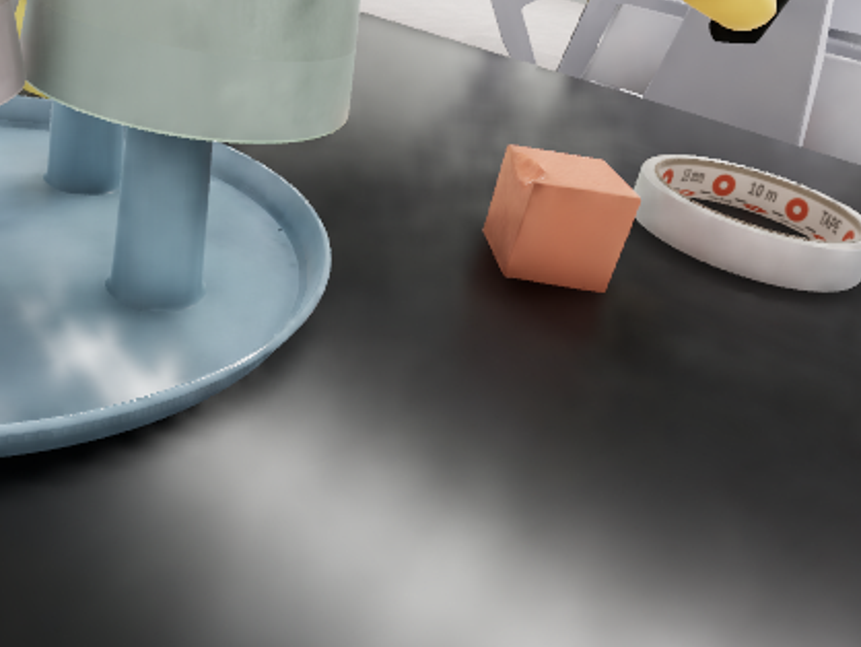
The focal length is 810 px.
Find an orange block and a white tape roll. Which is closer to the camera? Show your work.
Orange block: at (544, 213), depth ≈ 24.7 cm
White tape roll: at (748, 254), depth ≈ 28.8 cm
Comparison: 24.7 < 28.8
Closer to the camera: orange block
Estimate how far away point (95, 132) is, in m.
0.244
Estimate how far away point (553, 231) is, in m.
0.250
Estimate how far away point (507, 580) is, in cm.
14.6
